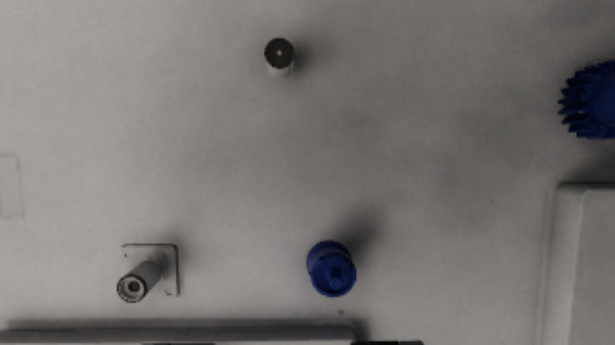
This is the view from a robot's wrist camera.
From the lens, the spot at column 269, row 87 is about 13.2 cm away.
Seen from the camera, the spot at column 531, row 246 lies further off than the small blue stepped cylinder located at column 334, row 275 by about 2.2 cm.
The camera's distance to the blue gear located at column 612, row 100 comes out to 11.9 cm.
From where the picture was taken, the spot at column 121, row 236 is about 13.3 cm away.
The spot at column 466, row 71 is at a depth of 13.5 cm.
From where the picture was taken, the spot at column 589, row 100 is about 12.6 cm away.
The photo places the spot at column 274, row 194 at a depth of 13.4 cm.
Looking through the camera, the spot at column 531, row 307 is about 14.1 cm away.
